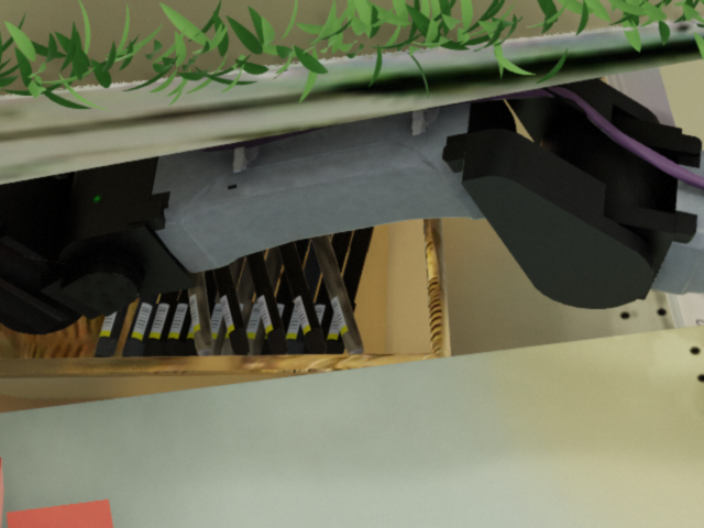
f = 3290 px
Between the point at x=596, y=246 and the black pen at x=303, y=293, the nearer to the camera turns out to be the point at x=596, y=246.
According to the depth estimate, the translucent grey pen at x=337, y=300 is 193 cm from the camera.
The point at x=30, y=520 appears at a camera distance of 166 cm.
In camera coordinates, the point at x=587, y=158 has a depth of 165 cm.
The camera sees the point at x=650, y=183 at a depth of 166 cm.
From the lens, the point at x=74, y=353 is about 193 cm away.
